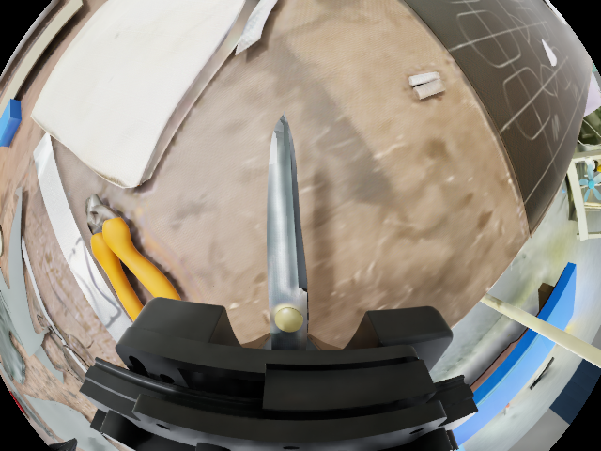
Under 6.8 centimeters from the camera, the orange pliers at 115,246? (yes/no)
no

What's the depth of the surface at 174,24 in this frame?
The surface at 174,24 appears at a camera distance of 13.7 centimeters.

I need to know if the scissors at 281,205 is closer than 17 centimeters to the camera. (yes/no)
yes

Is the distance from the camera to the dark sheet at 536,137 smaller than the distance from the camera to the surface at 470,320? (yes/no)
yes

